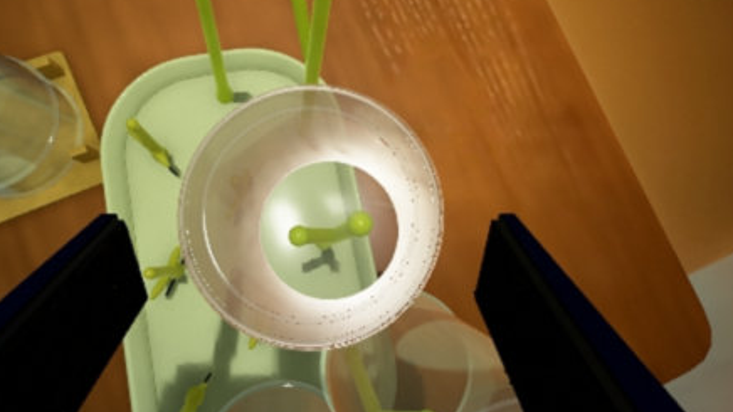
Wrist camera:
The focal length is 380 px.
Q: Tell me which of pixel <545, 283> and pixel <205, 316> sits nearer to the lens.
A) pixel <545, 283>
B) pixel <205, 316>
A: A
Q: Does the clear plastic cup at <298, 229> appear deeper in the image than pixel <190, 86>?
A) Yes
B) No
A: B
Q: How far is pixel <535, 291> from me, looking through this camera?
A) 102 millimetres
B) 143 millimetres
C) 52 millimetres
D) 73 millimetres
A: D
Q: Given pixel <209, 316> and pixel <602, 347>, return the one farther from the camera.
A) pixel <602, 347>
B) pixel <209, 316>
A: B
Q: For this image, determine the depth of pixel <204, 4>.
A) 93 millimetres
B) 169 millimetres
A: B
